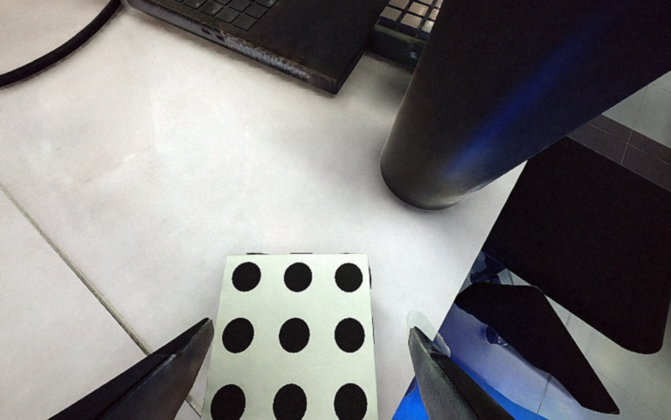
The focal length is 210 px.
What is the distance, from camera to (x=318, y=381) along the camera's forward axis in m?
0.070

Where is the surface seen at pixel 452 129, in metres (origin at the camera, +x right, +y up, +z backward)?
(0.048, 0.033, -0.085)

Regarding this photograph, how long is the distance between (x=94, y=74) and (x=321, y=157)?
0.219 m

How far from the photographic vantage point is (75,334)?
12.0 cm

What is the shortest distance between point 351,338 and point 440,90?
98 millimetres

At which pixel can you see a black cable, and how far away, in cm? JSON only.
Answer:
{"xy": [79, 40], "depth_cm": 19.4}

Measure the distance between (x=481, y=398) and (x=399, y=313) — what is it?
0.070m

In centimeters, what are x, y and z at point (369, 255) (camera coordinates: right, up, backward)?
(2.3, -3.1, -14.1)

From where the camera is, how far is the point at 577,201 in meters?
0.481

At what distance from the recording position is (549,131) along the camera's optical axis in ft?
0.238

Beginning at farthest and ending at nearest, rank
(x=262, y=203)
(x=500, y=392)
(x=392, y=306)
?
(x=500, y=392)
(x=262, y=203)
(x=392, y=306)

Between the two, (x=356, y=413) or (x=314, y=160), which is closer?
(x=356, y=413)

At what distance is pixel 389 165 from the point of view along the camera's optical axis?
5.53 inches

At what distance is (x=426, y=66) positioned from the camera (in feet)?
0.277

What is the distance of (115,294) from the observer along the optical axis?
12.8cm

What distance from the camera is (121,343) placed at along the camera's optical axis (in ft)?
0.391

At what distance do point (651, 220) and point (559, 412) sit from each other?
724 mm

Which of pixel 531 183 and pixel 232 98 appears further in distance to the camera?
pixel 531 183
